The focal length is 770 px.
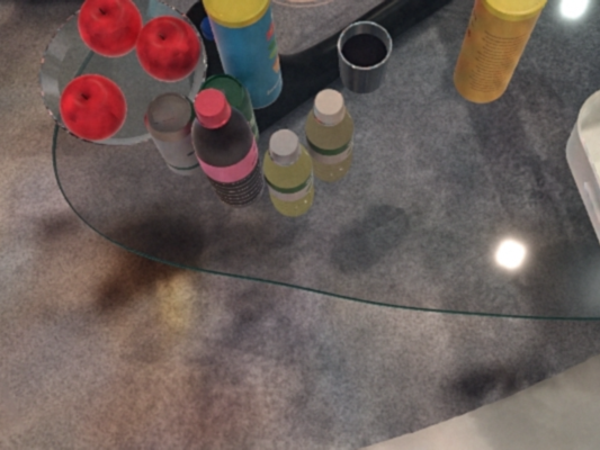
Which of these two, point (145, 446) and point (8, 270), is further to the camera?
point (8, 270)

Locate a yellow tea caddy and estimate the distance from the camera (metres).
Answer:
[484,43], 0.813 metres

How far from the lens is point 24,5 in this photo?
1.455 m

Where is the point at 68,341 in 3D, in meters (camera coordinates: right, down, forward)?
(-0.380, 0.191, 1.267)

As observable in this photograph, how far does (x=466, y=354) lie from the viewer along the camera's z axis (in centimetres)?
122.9

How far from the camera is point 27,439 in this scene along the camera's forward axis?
1.225 meters

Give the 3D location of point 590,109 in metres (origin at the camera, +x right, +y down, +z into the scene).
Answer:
(0.328, -0.130, 0.877)

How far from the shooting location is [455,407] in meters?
1.207

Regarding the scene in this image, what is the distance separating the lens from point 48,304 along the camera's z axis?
1.286m

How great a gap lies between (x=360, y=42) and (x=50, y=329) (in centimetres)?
71.8

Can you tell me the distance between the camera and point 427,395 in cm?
121.4

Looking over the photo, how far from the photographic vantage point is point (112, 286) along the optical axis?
1.290 metres

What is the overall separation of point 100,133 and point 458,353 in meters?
0.665

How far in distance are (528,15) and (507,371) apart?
647 millimetres

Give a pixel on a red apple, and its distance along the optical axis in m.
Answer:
(155, 47), 0.895 m

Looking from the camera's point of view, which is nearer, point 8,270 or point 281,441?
point 281,441

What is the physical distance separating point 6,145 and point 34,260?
0.223m

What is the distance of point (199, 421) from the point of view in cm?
122.0
